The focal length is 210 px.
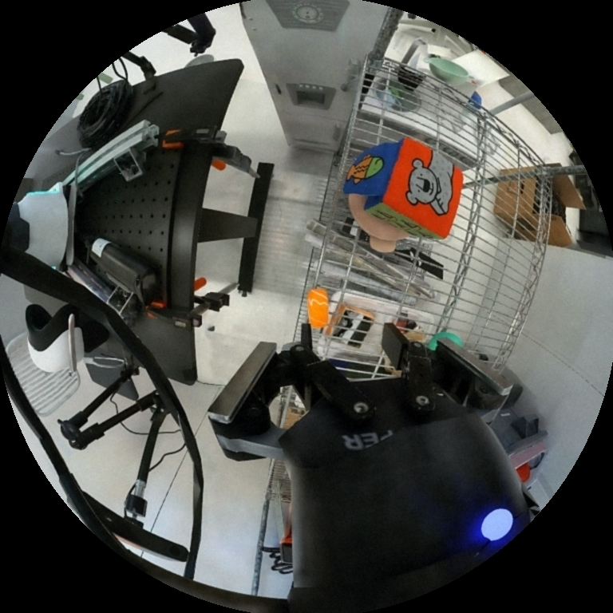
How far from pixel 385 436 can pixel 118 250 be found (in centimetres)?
38.7

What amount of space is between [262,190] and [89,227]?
730 millimetres

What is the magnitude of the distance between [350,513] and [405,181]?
213 mm

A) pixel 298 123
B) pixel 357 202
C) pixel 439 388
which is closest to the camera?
pixel 439 388

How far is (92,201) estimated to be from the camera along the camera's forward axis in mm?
228

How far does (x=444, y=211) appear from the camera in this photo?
15.9 centimetres

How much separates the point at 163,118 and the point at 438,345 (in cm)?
47.0

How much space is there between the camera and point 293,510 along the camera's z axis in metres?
0.041

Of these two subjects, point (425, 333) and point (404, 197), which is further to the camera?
point (425, 333)

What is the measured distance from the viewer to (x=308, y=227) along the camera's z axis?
0.796 m

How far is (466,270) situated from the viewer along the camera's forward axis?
12.21 inches

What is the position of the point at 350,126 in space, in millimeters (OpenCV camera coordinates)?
(67, -272, 239)

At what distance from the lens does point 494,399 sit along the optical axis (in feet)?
0.218

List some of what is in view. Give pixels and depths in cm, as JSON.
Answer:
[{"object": "cube", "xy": [409, 168], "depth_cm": 14.9}, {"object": "orange sushi toy", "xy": [315, 310], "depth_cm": 30.7}]

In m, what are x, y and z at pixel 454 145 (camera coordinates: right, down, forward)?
(0.478, -0.519, 0.434)

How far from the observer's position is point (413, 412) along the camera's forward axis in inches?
2.67

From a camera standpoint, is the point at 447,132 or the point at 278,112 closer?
the point at 447,132

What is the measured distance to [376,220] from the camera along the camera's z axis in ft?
0.815
